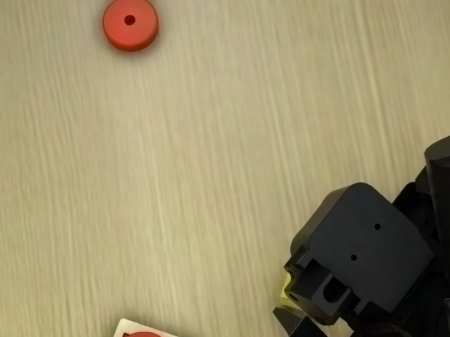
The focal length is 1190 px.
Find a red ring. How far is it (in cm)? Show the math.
Location: (140, 17)
Edges: (102, 26), (159, 26)
Size in the image = 159 - 102 = 57 px
Actual size ≈ 3.7 cm
Distance from the camera = focal length × actual size / size in the image = 1190 × 3.7 / 57 = 77.2 cm
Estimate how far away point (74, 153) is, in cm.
77.6
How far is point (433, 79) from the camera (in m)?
0.778
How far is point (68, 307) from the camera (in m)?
0.751
